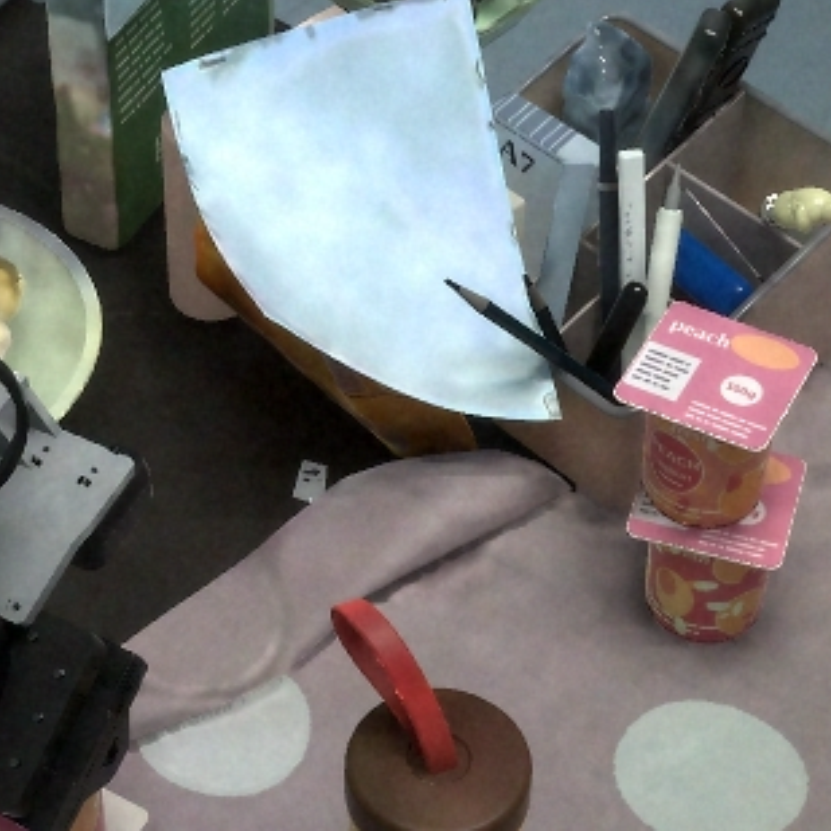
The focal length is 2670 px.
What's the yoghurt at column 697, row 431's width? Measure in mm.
Approx. 63 mm

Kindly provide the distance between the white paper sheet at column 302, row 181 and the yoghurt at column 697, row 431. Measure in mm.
Approx. 226 mm

